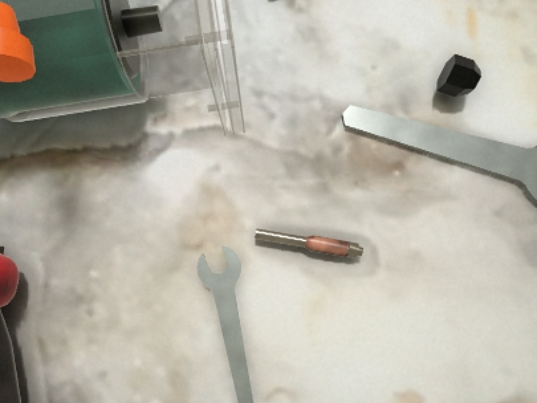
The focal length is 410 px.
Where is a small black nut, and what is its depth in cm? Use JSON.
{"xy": [456, 74], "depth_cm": 22.2}
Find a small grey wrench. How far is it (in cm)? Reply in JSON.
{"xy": [230, 318], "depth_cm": 22.7}
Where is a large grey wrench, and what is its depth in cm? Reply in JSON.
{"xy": [533, 174], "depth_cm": 23.4}
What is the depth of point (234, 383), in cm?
22.5
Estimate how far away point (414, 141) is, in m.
0.234
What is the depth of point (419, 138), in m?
0.234
